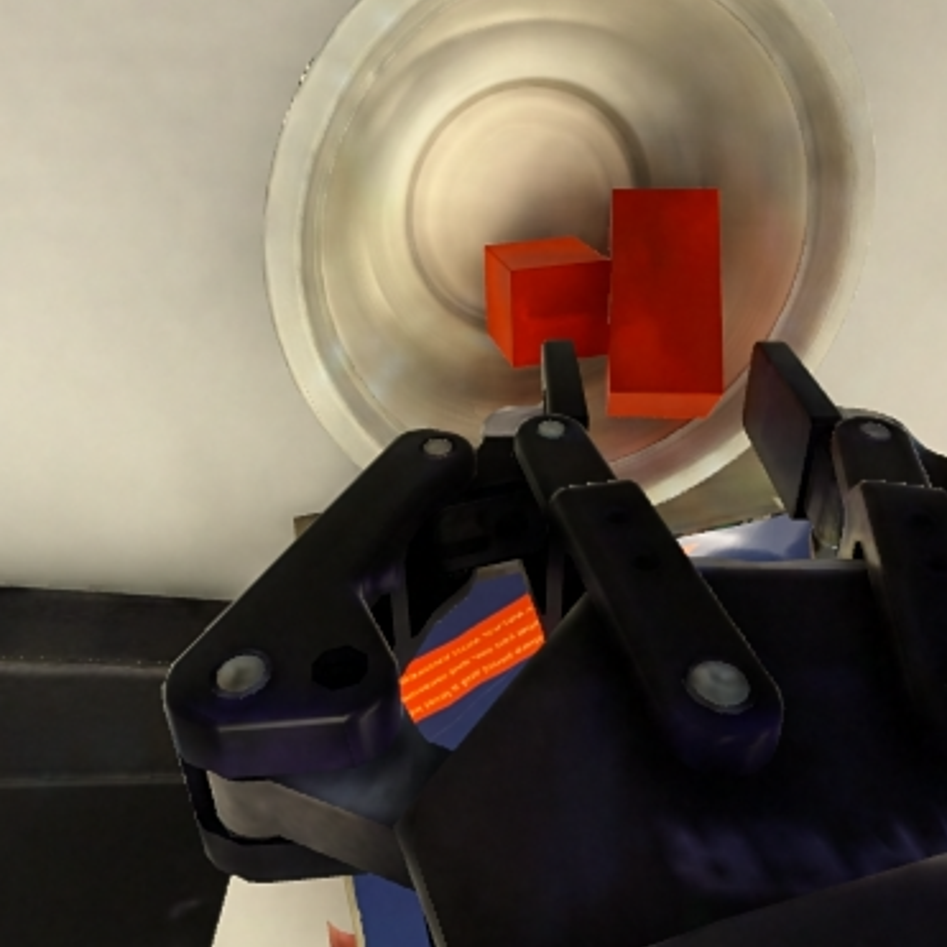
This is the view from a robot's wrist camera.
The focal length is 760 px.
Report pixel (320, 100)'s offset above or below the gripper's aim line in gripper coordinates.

5.8 cm up

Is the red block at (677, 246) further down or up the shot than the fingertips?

up

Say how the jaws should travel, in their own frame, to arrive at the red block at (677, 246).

1.2 cm to the right, 1.5 cm up, 4.8 cm forward

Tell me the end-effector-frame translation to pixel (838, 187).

5.2 cm to the right, 3.2 cm up, 4.6 cm forward

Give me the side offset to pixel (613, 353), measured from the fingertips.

0.6 cm to the left

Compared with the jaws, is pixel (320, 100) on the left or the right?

left

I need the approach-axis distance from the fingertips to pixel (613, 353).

about 2.9 cm

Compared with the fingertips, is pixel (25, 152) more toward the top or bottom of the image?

top

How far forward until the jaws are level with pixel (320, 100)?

about 0.6 cm

